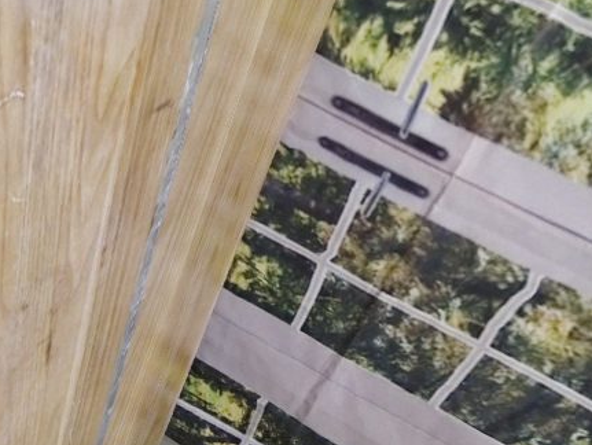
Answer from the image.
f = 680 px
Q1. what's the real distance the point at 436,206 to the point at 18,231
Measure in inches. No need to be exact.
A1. 19 inches.

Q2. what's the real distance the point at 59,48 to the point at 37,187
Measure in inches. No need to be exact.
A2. 3 inches.

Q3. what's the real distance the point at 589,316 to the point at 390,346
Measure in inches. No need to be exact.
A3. 9 inches.

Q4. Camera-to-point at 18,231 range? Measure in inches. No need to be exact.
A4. 13 inches.

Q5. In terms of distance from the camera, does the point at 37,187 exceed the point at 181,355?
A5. No.

